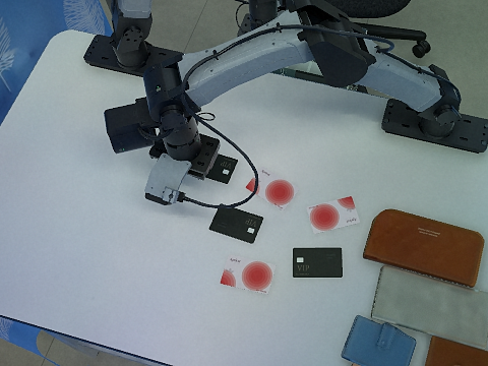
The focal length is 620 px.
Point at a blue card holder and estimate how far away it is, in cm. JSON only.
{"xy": [369, 346], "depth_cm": 100.9}
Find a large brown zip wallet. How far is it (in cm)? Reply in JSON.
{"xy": [439, 241], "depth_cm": 107.8}
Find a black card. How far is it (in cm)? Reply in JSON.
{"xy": [310, 260], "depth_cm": 108.5}
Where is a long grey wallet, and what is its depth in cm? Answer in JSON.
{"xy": [429, 302], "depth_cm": 103.6}
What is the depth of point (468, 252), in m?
1.07
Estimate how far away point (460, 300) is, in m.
1.04
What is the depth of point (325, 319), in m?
1.04
